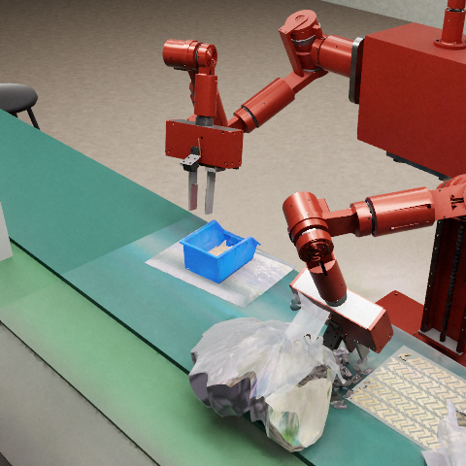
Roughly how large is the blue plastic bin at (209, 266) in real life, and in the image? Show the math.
Real size ~ 13.6 cm
Opposite edges: (185, 237), (244, 264)
Size in the image = sqrt((244 - 185)**2 + (264 - 237)**2) = 65 px
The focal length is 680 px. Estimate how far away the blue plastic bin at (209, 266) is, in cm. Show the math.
Depth = focal length * real size / size in the image = 680 * 13.6 / 65 = 142.3 cm
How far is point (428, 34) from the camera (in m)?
1.382
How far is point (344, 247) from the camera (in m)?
2.850
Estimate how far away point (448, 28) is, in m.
1.289
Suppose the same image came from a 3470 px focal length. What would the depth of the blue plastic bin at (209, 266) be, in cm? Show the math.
Depth = focal length * real size / size in the image = 3470 * 13.6 / 65 = 726.0 cm
